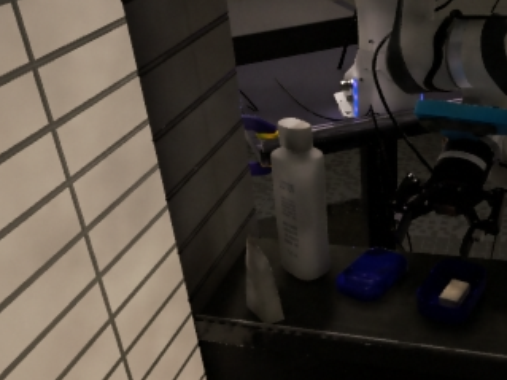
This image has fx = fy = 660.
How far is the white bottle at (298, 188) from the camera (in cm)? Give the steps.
True size ≈ 22.6 cm
Edges: (294, 117), (304, 279)
Size in pixels = √((304 − 294)² + (279 − 117)²) = 162 px
Distance = focal length × true size / size in pixels = 660 × 22.6 / 162 = 92.1 cm
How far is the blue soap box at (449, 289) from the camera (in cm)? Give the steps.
True size ≈ 7.3 cm
Edges: (427, 278), (476, 302)
Size in pixels = √((476 − 427)² + (302 − 278)²) = 55 px
Distance = focal length × true size / size in pixels = 660 × 7.3 / 55 = 87.6 cm
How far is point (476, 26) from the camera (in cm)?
85.3
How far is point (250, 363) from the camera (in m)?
0.903
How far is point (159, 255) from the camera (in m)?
1.080
